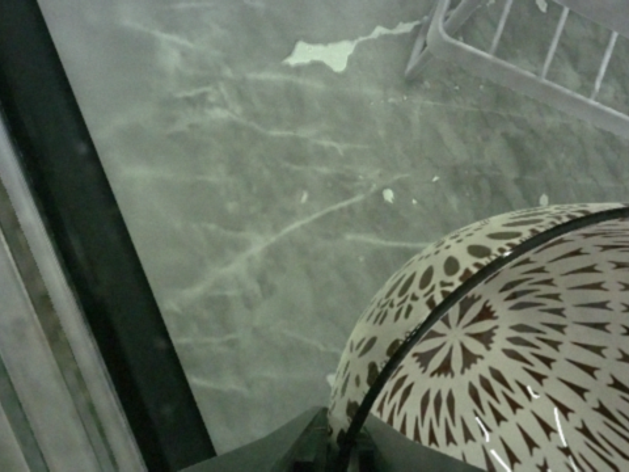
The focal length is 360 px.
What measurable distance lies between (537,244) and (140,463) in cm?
22.0

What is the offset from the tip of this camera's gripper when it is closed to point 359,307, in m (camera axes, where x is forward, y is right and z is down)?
(0.111, 0.019, -0.001)

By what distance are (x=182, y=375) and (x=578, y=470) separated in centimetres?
18.6

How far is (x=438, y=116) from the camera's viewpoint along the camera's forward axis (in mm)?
197

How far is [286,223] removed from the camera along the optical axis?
195 millimetres

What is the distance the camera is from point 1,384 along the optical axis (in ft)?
0.643

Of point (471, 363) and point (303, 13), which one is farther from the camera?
point (303, 13)

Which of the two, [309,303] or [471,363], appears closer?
[471,363]

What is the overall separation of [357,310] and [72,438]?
0.515ft

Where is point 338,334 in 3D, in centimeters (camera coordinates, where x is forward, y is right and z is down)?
(20.0, 1.4, 5.5)

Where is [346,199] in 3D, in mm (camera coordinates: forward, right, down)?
(197, 18, -20)

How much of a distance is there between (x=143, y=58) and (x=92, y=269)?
0.367ft

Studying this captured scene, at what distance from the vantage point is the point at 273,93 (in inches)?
7.54

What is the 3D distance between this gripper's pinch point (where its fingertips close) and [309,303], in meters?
0.109

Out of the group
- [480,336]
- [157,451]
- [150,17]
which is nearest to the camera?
[480,336]

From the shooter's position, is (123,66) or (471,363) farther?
(123,66)

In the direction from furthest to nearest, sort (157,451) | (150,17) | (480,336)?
1. (157,451)
2. (150,17)
3. (480,336)

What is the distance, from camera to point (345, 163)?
19.5 centimetres

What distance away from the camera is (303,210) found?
0.641 feet

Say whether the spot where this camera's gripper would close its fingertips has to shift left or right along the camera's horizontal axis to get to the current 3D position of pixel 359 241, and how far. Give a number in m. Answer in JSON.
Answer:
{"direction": "right", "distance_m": 0.019}

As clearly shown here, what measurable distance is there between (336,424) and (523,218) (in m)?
0.054

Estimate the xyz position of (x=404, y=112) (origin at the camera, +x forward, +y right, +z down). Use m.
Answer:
(0.196, 0.050, -0.069)

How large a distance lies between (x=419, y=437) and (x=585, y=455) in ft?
0.181

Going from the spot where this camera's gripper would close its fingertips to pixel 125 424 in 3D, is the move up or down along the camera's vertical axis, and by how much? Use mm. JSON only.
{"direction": "down", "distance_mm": 55}

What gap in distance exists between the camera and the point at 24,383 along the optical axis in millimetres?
189

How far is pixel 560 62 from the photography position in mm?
200

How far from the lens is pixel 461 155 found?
19.9 cm
